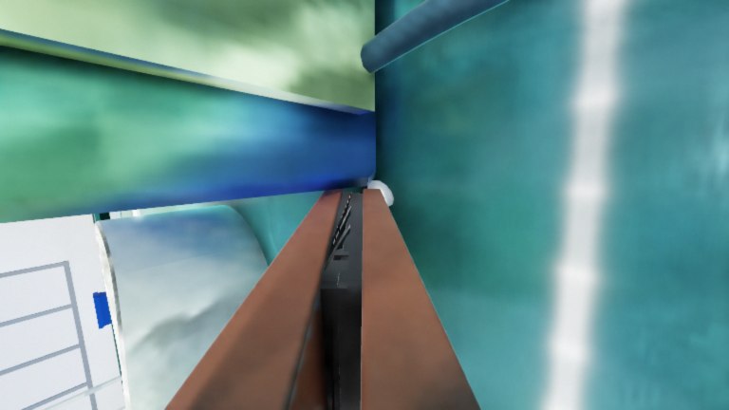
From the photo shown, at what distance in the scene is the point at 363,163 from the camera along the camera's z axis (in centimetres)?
6.3

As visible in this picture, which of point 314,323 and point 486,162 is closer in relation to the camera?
point 314,323

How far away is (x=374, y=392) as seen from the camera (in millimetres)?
18

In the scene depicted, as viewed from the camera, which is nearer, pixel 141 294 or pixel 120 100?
pixel 120 100

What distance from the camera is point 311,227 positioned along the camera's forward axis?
0.043 m

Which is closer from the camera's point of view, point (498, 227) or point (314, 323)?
point (314, 323)

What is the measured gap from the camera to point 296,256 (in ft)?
0.113

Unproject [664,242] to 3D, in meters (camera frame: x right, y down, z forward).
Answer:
(0.042, 0.005, 0.037)

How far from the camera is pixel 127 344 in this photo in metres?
0.082

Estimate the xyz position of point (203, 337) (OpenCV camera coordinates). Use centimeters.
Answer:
(-5.9, 4.9, 9.6)

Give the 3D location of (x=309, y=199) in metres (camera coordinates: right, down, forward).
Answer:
(-0.019, -0.002, 0.092)

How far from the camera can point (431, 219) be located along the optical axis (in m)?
0.061

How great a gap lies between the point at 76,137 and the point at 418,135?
0.181 feet

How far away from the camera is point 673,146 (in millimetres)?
35

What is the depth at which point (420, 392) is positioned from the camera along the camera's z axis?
0.018 meters

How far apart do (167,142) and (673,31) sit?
0.224 feet

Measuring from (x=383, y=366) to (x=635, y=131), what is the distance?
1.85 inches

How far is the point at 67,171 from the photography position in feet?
0.093

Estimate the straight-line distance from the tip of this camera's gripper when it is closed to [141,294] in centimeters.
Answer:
7.8

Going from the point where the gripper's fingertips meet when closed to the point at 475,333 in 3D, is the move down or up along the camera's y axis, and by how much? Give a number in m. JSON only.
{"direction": "down", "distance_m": 0.020}

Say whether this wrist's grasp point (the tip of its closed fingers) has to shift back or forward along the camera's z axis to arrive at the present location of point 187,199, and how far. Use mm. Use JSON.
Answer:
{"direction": "back", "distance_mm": 30}

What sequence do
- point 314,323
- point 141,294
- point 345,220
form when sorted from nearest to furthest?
point 314,323 → point 345,220 → point 141,294

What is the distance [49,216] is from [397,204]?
0.058 m

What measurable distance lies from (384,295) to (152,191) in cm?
3.3

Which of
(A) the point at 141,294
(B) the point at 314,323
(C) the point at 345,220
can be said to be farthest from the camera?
(A) the point at 141,294

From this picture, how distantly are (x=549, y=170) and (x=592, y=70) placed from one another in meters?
0.016

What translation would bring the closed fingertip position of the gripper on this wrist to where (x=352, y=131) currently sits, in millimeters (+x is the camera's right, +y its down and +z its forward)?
(0, -26, -8)
